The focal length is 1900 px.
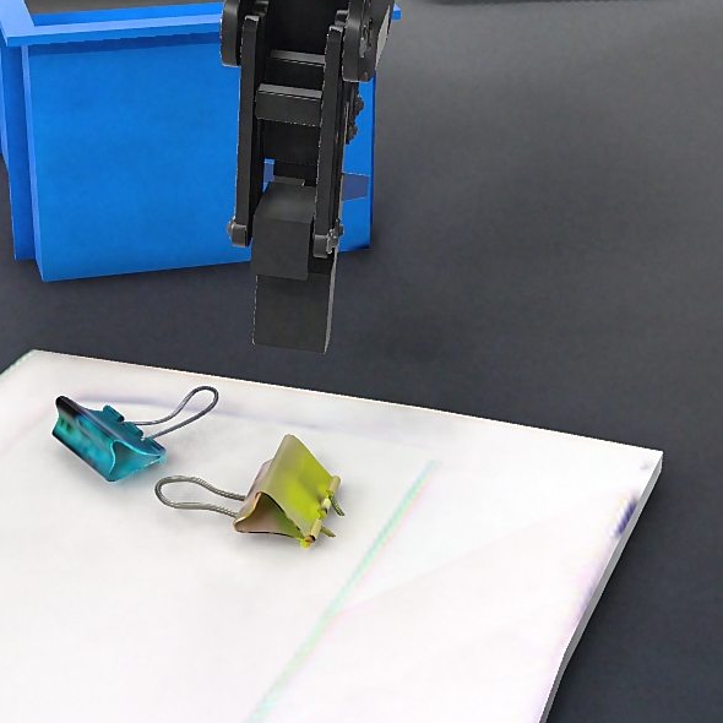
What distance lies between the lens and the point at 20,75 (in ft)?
1.796

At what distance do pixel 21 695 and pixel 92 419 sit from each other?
9.2 cm

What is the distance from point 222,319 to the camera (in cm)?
54.2

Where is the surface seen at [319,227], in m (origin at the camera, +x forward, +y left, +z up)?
(0.359, 0.008, 0.025)

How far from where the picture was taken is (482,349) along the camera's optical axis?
1.734ft

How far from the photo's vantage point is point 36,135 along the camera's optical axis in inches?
21.22

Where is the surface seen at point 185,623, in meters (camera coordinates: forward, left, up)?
(0.400, 0.037, -0.055)

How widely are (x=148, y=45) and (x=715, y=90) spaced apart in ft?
0.882

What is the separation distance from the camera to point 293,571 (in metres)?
0.417

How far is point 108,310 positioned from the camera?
546mm

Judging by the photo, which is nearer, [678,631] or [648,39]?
[678,631]

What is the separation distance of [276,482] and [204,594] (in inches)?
1.27

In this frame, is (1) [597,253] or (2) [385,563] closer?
(2) [385,563]

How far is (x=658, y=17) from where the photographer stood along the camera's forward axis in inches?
31.48

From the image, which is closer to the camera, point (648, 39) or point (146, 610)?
point (146, 610)

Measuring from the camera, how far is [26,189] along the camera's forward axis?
564 mm

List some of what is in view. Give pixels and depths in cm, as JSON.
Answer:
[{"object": "yellow binder clip", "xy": [299, 482], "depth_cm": 43.4}, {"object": "teal binder clip", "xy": [109, 436], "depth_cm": 44.6}]

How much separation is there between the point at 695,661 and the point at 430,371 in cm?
13.9
